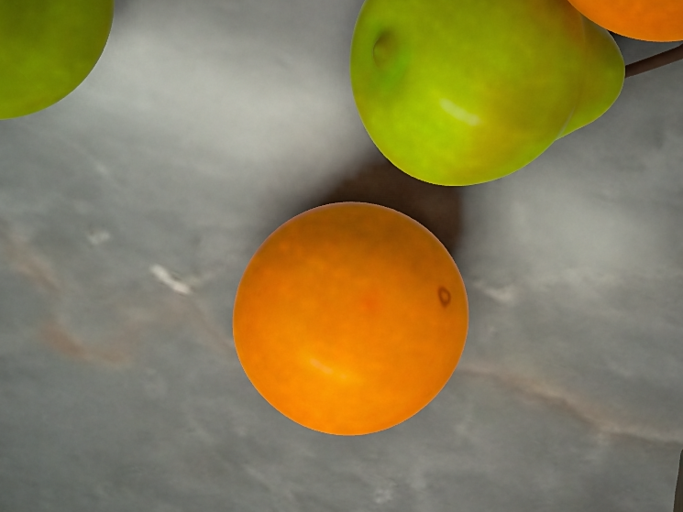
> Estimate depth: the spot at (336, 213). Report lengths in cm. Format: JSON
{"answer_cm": 18.5}
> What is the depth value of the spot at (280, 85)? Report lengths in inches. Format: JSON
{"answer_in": 7.6}
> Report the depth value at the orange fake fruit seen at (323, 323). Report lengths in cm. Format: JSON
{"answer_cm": 17.7}
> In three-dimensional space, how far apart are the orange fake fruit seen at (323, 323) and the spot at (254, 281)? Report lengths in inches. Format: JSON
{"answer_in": 0.5}
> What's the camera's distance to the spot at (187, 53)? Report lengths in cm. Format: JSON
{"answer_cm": 19.2}
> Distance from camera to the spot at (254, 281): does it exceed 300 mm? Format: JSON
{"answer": false}
